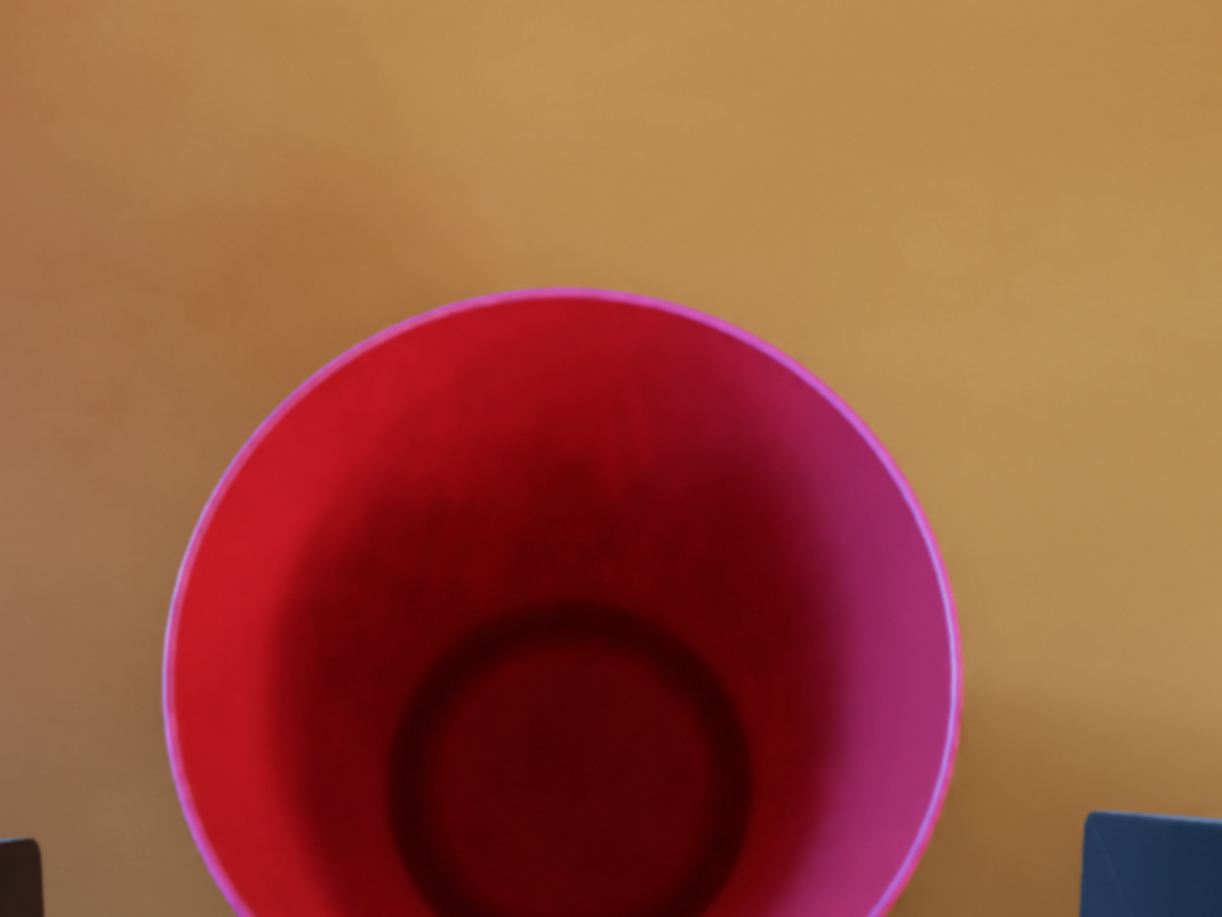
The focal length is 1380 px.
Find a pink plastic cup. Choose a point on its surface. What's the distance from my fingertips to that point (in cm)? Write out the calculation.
Where the fingertips would meet: pixel (558, 902), depth ≈ 11.9 cm
Pink plastic cup: pixel (669, 579), depth ≈ 20.4 cm
Forward = object depth − fingertip depth = 20.4 − 11.9 = 8.5 cm
Right of the fingertips ≈ 1.6 cm
Down from the fingertips ≈ -1.7 cm
Total distance = √(forward² + right² + down²) = √(8.5² + 1.6² + (-1.7)²) = 8.8 cm
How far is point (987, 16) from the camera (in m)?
0.27
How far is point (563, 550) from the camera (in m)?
0.20
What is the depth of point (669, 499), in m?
0.19
